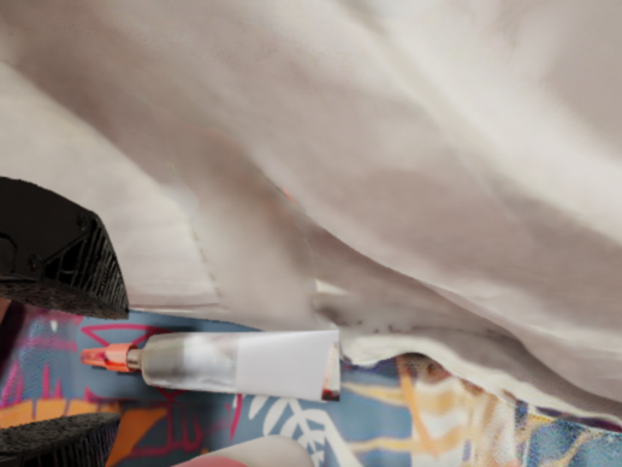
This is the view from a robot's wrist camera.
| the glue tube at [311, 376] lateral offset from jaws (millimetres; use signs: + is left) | -71 |
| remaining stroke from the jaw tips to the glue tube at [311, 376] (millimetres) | 48 |
